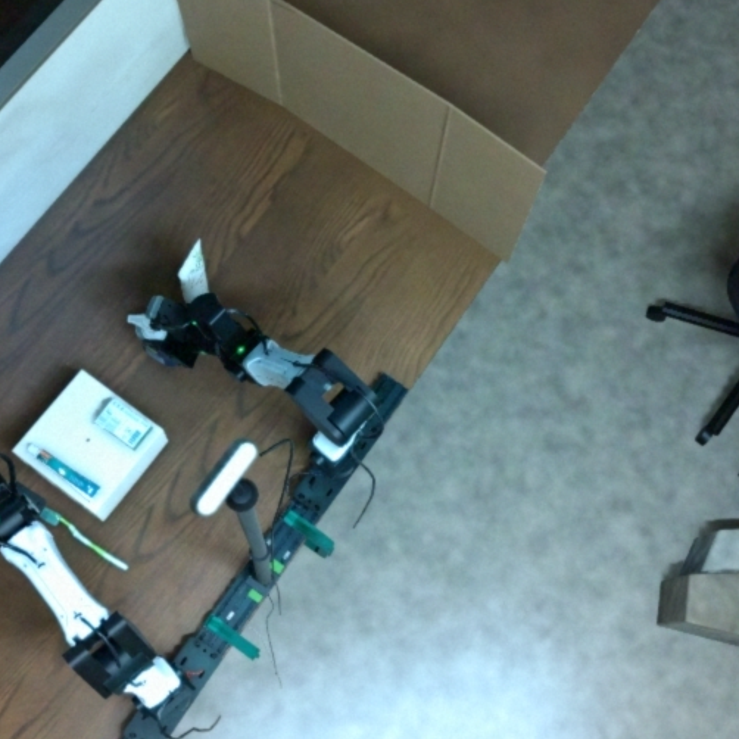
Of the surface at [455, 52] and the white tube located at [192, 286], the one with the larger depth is the surface at [455, 52].
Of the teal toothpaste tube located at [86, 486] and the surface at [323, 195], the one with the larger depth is the surface at [323, 195].
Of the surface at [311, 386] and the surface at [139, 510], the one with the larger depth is the surface at [139, 510].
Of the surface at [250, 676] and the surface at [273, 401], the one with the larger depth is the surface at [250, 676].
